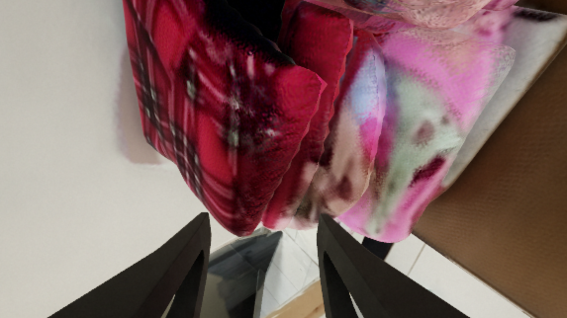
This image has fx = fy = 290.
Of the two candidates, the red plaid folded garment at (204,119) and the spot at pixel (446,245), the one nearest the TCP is the red plaid folded garment at (204,119).
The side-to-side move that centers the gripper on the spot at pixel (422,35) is 0.085 m to the right.
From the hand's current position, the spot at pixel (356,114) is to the right.
